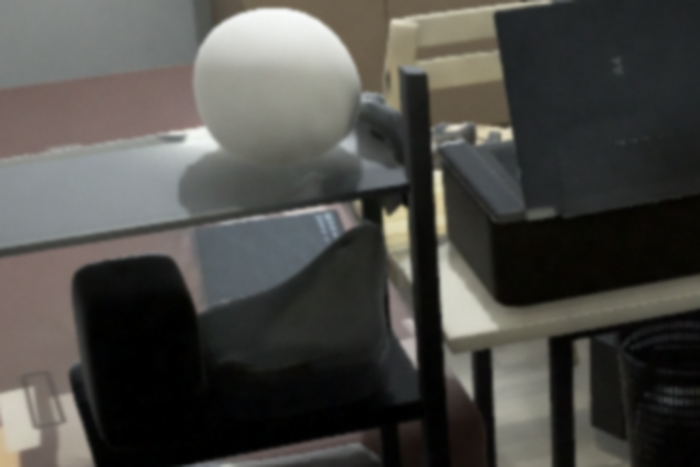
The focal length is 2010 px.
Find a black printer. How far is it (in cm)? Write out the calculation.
Pixel: (622, 184)
Edges: (578, 0), (619, 288)
Span in pixels = √((619 - 578)² + (288 - 0)²) = 291 px
True span ≈ 43.5 cm
Depth = focal length · true span / span in pixels = 2010 · 43.5 / 291 = 300.5 cm
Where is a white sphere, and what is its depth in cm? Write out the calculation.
Pixel: (252, 70)
Edges: (197, 100), (357, 73)
Span in pixels = √((357 - 197)² + (100 - 73)²) = 162 px
True span ≈ 22.2 cm
Depth = focal length · true span / span in pixels = 2010 · 22.2 / 162 = 275.4 cm
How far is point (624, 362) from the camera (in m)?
3.711
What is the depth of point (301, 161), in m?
2.798
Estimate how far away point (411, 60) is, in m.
4.279
